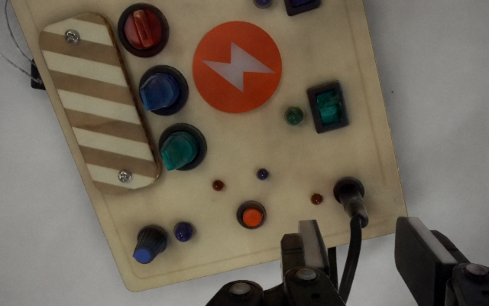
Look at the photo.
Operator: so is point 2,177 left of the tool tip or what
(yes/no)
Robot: yes
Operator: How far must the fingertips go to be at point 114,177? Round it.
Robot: 12 cm
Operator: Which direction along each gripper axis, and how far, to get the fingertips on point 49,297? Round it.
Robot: left by 17 cm, down by 8 cm, forward by 8 cm
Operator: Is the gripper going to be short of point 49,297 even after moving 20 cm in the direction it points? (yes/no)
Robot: no
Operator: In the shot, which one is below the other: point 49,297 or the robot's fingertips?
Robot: point 49,297
